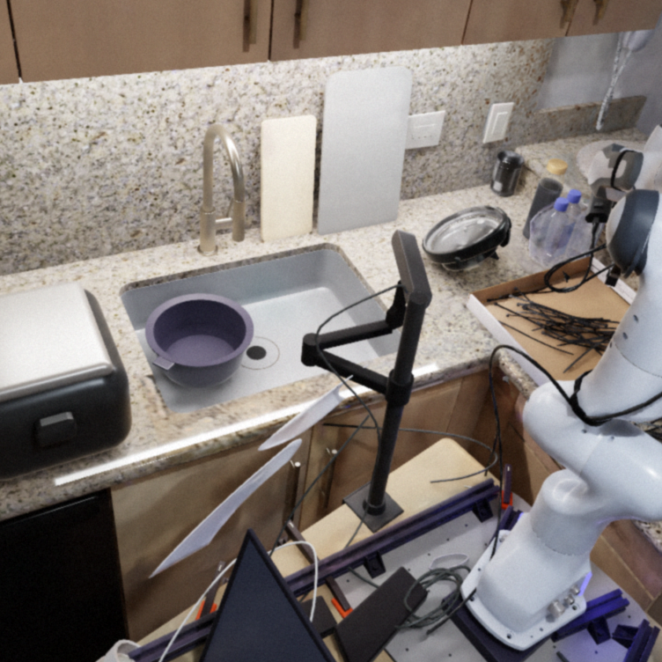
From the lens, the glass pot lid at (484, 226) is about 189 cm away.
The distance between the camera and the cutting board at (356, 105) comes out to 178 cm.
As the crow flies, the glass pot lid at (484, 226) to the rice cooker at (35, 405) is 115 cm.
